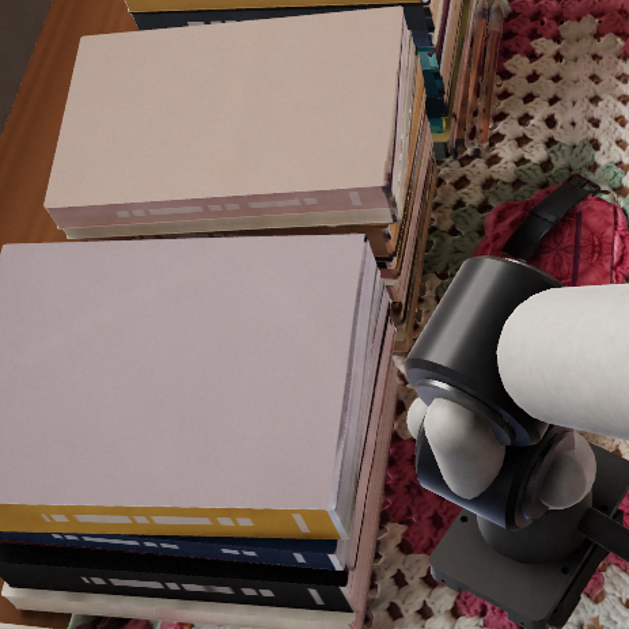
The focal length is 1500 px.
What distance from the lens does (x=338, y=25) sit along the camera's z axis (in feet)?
3.074

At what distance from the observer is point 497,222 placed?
1.034 metres

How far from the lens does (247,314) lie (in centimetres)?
85.3

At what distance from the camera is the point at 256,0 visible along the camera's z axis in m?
0.997

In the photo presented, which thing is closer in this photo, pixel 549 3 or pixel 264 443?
pixel 264 443

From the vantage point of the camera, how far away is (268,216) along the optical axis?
90.5cm

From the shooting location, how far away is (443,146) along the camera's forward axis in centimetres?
107.0

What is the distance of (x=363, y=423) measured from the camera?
84.4cm

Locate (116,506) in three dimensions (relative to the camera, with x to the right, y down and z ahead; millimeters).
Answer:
(-107, 103, 810)

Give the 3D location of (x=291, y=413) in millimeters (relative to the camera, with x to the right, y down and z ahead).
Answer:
(-12, 54, 813)

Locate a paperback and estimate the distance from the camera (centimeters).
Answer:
(185, 112), 92.7 centimeters

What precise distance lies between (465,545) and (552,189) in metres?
0.369

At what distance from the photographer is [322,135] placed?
0.893 meters

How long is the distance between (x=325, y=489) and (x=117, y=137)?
279 millimetres

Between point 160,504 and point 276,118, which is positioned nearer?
point 160,504

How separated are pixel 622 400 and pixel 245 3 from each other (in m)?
0.568

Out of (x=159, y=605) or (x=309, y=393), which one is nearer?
(x=309, y=393)

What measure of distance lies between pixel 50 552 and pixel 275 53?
0.336 metres
